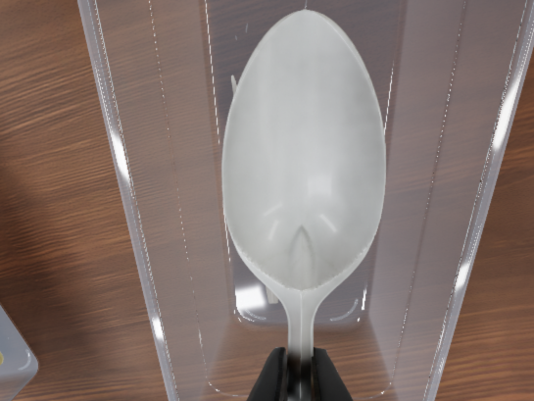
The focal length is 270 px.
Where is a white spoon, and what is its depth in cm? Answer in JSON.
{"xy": [307, 96], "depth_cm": 5.6}
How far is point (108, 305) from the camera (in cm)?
24.0
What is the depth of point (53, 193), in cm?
20.5
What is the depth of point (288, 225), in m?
0.07
